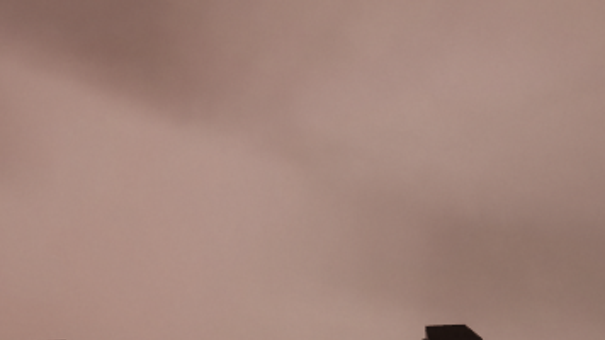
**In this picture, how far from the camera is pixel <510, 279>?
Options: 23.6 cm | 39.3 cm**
23.6 cm

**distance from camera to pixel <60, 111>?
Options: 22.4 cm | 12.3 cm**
22.4 cm

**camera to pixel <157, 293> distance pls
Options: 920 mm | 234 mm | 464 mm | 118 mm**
234 mm

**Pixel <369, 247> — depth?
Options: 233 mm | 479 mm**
233 mm

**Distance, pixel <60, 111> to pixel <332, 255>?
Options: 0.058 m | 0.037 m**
0.058 m

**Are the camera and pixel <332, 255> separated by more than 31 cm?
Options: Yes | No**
No

